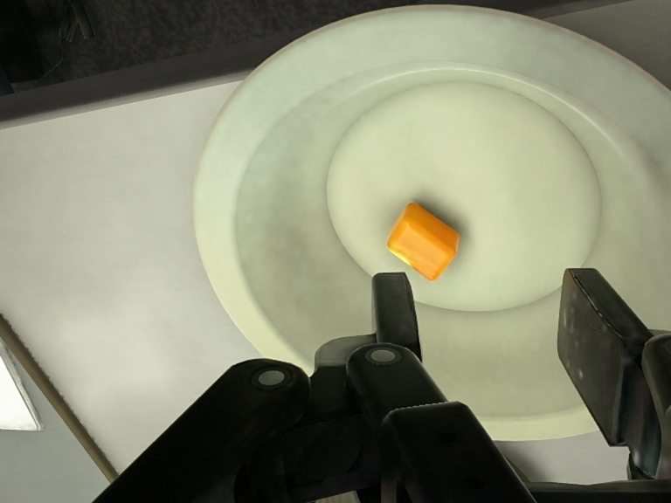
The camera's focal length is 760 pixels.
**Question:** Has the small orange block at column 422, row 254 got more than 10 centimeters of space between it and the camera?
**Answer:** yes

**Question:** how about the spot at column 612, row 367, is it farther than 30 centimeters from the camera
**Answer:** no

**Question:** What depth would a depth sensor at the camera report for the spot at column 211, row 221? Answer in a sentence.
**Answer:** The camera is separated from the spot at column 211, row 221 by 23.2 centimeters.

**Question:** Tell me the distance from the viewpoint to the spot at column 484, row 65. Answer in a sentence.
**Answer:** The spot at column 484, row 65 appears at a camera distance of 18.1 centimeters.

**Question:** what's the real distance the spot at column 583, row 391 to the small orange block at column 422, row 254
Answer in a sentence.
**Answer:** The spot at column 583, row 391 and the small orange block at column 422, row 254 sit about 10.1 centimeters from each other.

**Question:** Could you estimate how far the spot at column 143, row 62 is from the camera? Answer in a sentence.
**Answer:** The picture puts the spot at column 143, row 62 at a depth of 110.9 centimeters.

